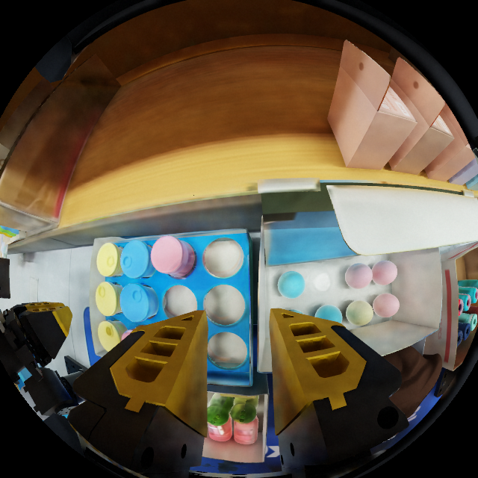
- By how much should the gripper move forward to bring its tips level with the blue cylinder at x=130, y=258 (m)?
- 0.110m
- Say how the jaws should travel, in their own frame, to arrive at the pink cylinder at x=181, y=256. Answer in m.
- Left by 0.058m; down by 0.018m; forward by 0.097m
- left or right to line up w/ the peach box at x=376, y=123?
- Right
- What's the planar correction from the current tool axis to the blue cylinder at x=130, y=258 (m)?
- Left by 0.133m; down by 0.030m
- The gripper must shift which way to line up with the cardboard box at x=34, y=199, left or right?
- Left
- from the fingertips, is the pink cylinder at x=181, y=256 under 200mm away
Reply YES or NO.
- YES
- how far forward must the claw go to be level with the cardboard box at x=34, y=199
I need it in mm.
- 60mm
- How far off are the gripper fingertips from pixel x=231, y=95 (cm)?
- 19.8cm
